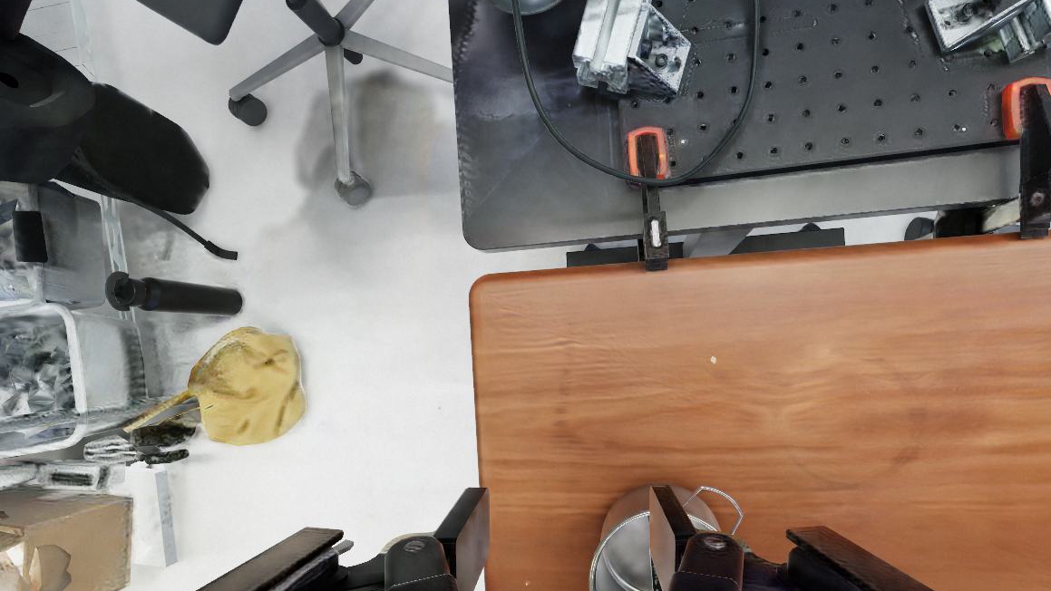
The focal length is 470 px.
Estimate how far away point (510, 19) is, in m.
0.398
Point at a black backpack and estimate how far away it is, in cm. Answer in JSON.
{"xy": [136, 154], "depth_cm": 108.5}
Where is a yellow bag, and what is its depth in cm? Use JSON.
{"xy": [254, 410], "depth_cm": 115.5}
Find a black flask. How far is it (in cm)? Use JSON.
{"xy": [193, 301], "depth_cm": 114.7}
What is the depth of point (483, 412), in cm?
37.9
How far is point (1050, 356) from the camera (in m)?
0.327
